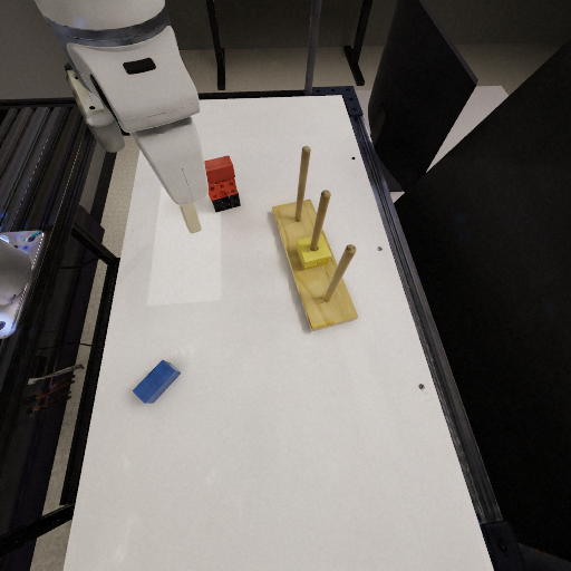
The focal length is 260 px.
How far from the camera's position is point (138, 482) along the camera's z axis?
1.209 feet

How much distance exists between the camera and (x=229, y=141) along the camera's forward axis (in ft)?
2.187

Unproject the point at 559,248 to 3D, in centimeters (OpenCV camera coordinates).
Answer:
(44.1, -6.0, 42.1)

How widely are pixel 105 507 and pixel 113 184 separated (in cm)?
209.9

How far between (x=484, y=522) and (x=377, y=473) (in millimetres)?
166

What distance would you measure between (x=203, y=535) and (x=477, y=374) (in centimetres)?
53.7

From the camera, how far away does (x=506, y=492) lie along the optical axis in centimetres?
45.1

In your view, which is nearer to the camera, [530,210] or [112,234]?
[530,210]

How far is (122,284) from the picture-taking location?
493 mm

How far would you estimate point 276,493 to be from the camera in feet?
1.206

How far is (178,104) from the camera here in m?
0.200

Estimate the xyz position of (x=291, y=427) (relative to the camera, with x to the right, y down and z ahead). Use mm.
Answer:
(9, 218, 402)

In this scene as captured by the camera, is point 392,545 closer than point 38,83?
Yes

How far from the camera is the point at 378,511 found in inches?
14.27

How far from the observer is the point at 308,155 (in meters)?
0.398

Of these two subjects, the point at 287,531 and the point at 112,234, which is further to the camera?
the point at 112,234

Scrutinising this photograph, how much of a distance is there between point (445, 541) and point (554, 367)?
12.01 inches
